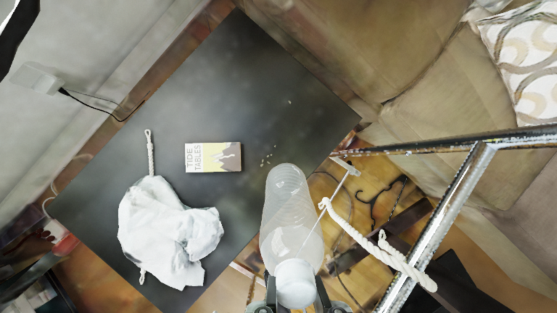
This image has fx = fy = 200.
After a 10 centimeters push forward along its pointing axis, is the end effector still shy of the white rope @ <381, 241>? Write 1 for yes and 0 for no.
1
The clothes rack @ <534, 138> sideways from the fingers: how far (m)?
right 0.242 meters
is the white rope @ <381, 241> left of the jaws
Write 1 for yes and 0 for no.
0
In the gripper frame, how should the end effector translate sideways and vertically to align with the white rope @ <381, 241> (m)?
right 0.189 meters, down 0.056 meters
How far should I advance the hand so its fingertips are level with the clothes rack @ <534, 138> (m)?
0.036 meters
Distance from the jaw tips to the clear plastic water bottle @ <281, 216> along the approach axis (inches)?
0.7 inches
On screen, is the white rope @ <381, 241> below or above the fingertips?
above
